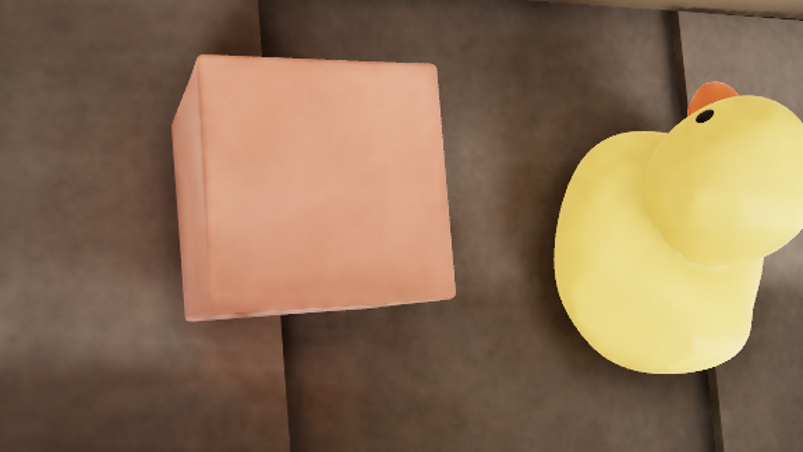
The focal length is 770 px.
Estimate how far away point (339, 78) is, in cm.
10.8
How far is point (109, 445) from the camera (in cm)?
12.9
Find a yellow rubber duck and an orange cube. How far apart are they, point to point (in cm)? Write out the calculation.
Yellow rubber duck: pixel (697, 189), depth: about 12.9 cm
Orange cube: pixel (340, 162), depth: about 10.7 cm
Difference across the image: about 5.9 cm
Depth difference = 12.9 - 10.7 = 2.2 cm
Total distance = sqrt(difference across the image^2 + depth difference^2) = sqrt(5.9^2 + 2.2^2) = 6.3 cm
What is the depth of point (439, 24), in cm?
16.0
